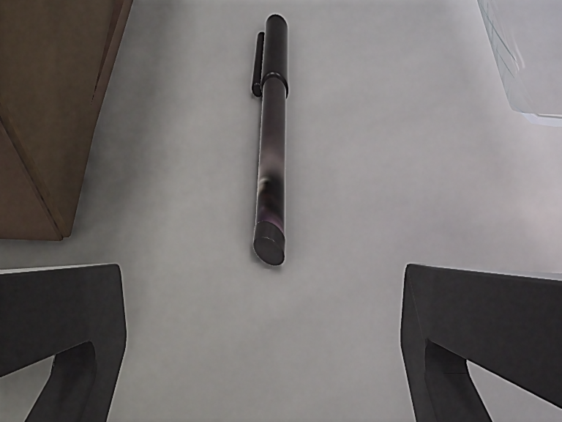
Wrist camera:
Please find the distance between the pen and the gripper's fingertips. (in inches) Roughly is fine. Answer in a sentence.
The gap from the gripper tips to the pen is around 4 inches.
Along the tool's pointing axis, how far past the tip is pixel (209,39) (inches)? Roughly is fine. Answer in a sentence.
Along the gripper's pointing direction, pixel (209,39) lies ahead of the fingertips by 7 inches.
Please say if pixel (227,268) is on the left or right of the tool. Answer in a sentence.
Relative to the gripper, pixel (227,268) is on the left.
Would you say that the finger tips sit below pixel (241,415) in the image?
Nope.
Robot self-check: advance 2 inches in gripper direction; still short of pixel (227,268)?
yep
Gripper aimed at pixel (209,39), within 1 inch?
nope
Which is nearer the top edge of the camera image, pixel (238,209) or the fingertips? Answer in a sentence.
Pixel (238,209) is nearer the top of the camera image than the fingertips.
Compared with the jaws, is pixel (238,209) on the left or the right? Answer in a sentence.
Horizontally, pixel (238,209) is offset from the gripper to the left.
